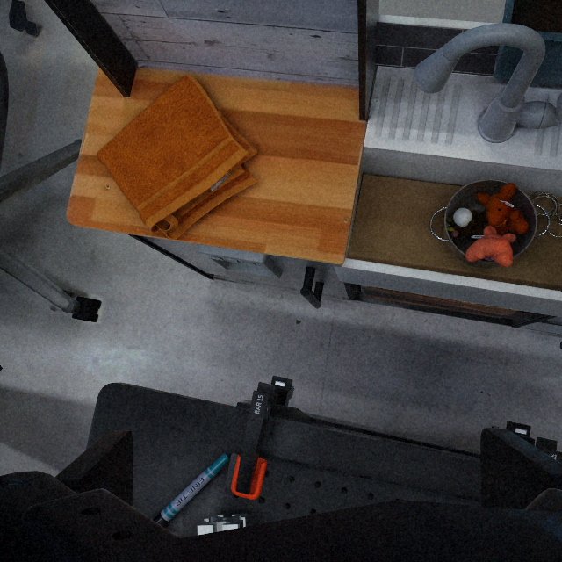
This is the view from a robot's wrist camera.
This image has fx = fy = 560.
<question>I need to line up with the point at (394, 486). How far sideways?
1. 10 cm to the left 2. 10 cm to the right</question>
<answer>2</answer>
<question>From this vantage point, how far off is the marker?
1. 24 cm 2. 37 cm 3. 56 cm 4. 85 cm</question>
<answer>3</answer>
<question>Along the approach direction, how far is the point at (394, 486) past the fingertips?
1. 84 cm 2. 38 cm</question>
<answer>2</answer>
<question>Moving forward 68 cm along where it's aimed, does the hand stay short of the point at (289, 440)?
1. Yes 2. No</question>
<answer>2</answer>
<question>left or right of the jaws: the marker
1. right 2. left</question>
<answer>2</answer>
<question>Which way is the point at (250, 470) from the hand, and how far along each of the hand's axes?
1. 4 cm to the left, 13 cm down and 38 cm forward 2. 4 cm to the right, 13 cm down and 38 cm forward 3. 4 cm to the right, 13 cm up and 38 cm forward 4. 4 cm to the left, 13 cm up and 38 cm forward</question>
<answer>1</answer>
<question>To aim at the marker, must I shift up or down in what my camera sees?
1. down 2. up</question>
<answer>1</answer>
